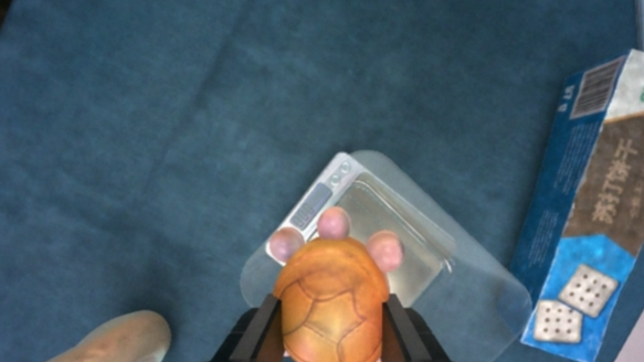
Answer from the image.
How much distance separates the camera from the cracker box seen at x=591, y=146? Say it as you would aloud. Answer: six inches
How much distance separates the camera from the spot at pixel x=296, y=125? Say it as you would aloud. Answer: eight inches
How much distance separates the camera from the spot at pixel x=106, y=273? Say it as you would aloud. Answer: nine inches
